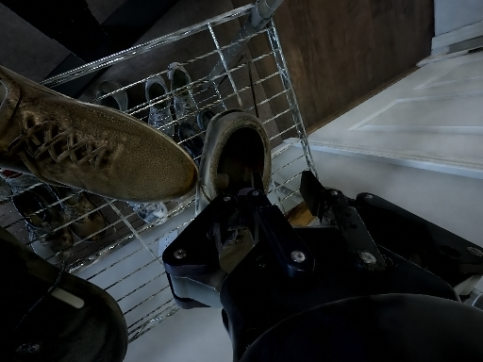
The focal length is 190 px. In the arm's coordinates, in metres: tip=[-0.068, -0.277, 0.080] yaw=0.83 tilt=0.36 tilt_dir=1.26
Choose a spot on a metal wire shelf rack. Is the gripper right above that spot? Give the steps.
Metal wire shelf rack: pixel (264, 8)
Going straight down, the gripper lands at: (238, 159)
Gap right in the image ≈ 0.048 m
Gap up in the image ≈ 0.198 m
Image right, in the arm's axes = (cos(yaw), sin(yaw)) = (cos(0.83), sin(0.83)) = (0.675, 0.738)
Image up, in the arm's axes = (-sin(yaw), cos(yaw)) = (-0.738, 0.675)
Move = gap right * image right + gap up * image up = 0.048 * (0.675, 0.738) + 0.198 * (-0.738, 0.675) = (-0.114, 0.169) m
New position = tip + move = (-0.068, -0.277) + (-0.114, 0.169) = (-0.182, -0.108) m
Length of the move = sqrt((-0.114)^2 + 0.169^2) = 0.204 m
Lined up (within 0.02 m)? 0.204 >= 0.02, so no
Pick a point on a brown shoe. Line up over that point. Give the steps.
Brown shoe: pixel (69, 143)
Going straight down, the gripper lands at: (238, 159)
Gap right in the image ≈ -0.171 m
Gap up in the image ≈ 0.036 m
Image right, in the arm's axes = (cos(yaw), sin(yaw)) = (cos(0.83), sin(0.83)) = (0.675, 0.738)
Image up, in the arm's axes = (-sin(yaw), cos(yaw)) = (-0.738, 0.675)
Move = gap right * image right + gap up * image up = -0.171 * (0.675, 0.738) + 0.036 * (-0.738, 0.675) = (-0.142, -0.102) m
New position = tip + move = (-0.068, -0.277) + (-0.142, -0.102) = (-0.210, -0.379) m
Length of the move = sqrt((-0.142)^2 + (-0.102)^2) = 0.175 m
Lined up to begin with (within 0.02 m)? 0.175 >= 0.02, so no
